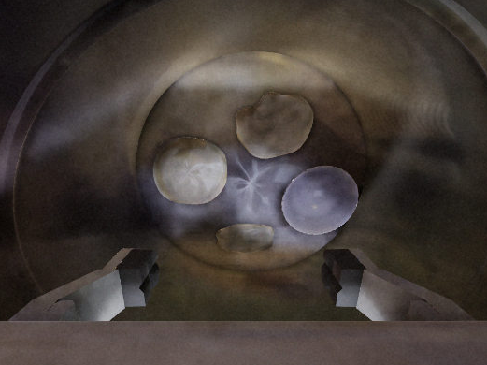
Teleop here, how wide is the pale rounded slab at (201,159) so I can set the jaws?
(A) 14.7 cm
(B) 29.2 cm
A
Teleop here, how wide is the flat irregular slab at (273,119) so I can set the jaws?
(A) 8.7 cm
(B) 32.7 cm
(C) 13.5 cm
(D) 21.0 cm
C
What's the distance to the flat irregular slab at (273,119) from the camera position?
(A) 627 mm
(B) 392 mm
B
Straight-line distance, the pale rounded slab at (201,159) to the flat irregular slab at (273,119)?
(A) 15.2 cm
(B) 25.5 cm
A
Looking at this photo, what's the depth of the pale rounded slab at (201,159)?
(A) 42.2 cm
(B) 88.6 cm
A
